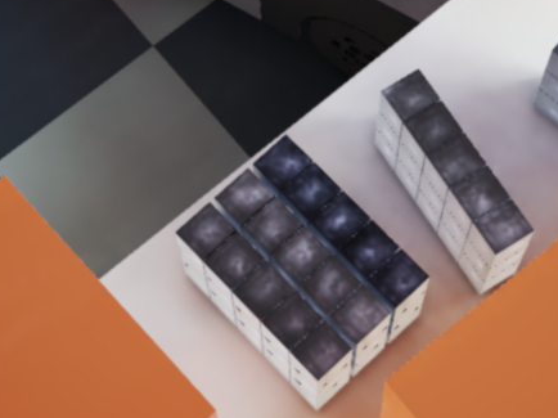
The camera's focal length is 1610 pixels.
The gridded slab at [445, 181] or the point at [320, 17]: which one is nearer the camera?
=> the gridded slab at [445, 181]
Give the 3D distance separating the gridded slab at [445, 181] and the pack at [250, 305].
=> 0.21 metres
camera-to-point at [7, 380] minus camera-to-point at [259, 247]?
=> -0.41 metres
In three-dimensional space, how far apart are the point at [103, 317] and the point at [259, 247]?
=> 0.41 metres
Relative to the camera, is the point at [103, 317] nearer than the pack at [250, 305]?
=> yes
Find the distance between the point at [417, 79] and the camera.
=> 1.51 metres
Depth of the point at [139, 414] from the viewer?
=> 1.06 metres
